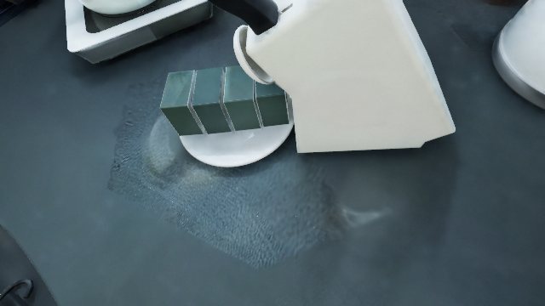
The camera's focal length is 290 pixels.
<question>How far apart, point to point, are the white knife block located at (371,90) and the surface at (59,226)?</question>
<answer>244 millimeters</answer>
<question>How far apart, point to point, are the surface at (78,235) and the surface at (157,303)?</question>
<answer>86 millimeters</answer>
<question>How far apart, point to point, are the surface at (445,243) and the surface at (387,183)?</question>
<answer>51 millimeters</answer>
